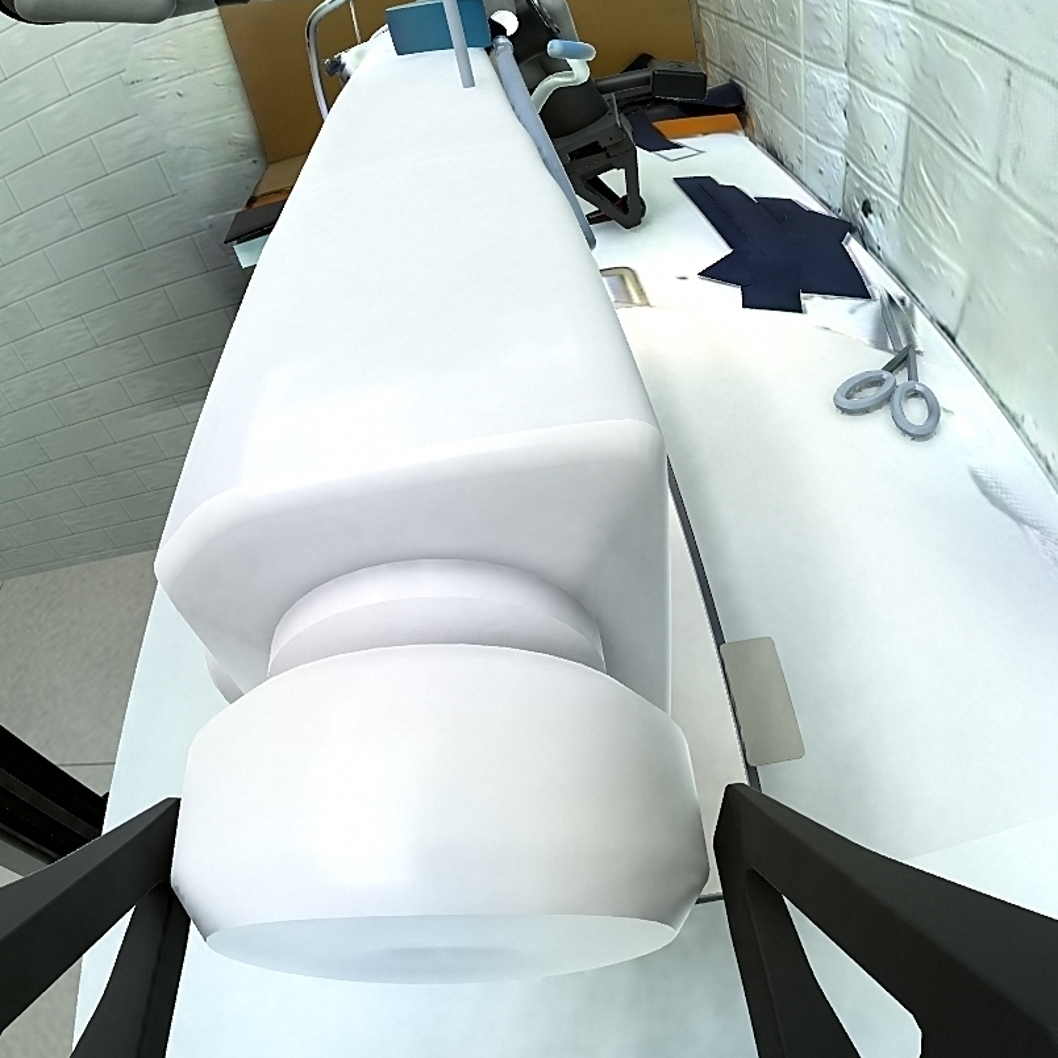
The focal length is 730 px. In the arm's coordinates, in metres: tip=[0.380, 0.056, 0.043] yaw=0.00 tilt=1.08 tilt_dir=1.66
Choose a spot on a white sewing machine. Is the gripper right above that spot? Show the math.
White sewing machine: at (423, 415)
Where the gripper would land: (490, 884)
Error right in the picture ≈ 0.006 m, after correcting for the viewing angle (in raw pixels, the point is left of the landing spot)
Error up in the picture ≈ 0.041 m
Picture right, in the arm's axes = (cos(yaw), sin(yaw)) = (cos(0.00), sin(0.00)) = (1.000, 0.000)
Picture up, in the arm's axes = (-sin(yaw), cos(yaw)) = (0.000, 1.000)
Move = error right × picture right + error up × picture up = 0.006 × (1.000, 0.000) + 0.041 × (0.000, 1.000) = (0.006, 0.041) m
Target = tip + move = (0.380, 0.056) + (0.006, 0.041) = (0.386, 0.097) m
Distance to move = √(0.006² + 0.041²) = 0.041 m
Lined up (within 0.02 m)? 0.041 ≥ 0.02, so no
